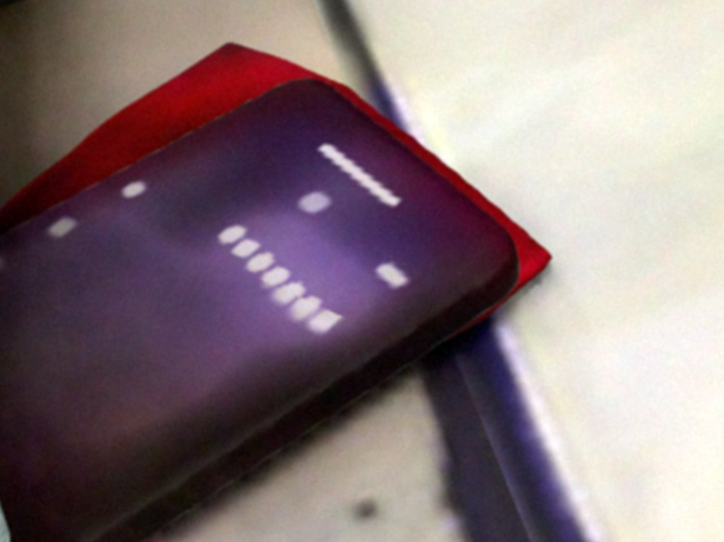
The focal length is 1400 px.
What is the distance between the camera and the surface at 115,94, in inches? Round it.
14
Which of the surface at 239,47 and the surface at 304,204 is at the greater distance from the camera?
surface at 239,47
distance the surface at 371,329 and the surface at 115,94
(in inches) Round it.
5
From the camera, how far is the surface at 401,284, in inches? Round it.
10
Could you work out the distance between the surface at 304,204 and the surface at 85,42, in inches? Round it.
5
